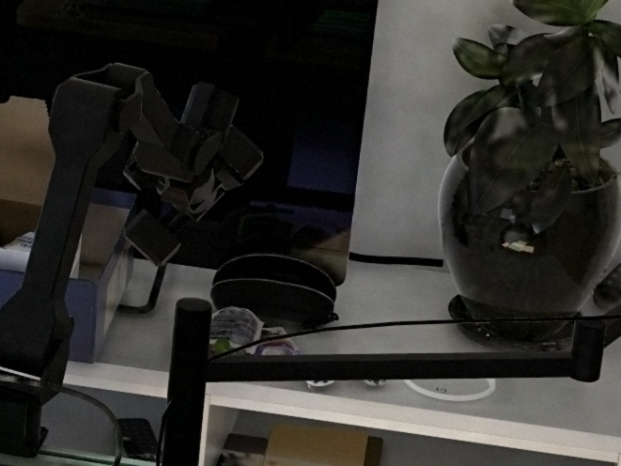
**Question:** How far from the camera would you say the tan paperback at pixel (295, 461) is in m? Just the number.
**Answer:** 4.30

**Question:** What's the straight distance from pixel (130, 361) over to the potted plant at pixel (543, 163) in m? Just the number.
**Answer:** 0.58

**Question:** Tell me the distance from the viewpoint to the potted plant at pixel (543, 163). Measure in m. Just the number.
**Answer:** 4.06

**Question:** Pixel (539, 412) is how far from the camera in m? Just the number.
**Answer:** 4.09

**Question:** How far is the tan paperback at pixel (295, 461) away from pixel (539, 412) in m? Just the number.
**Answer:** 0.38

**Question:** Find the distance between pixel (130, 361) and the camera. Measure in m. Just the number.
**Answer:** 4.12

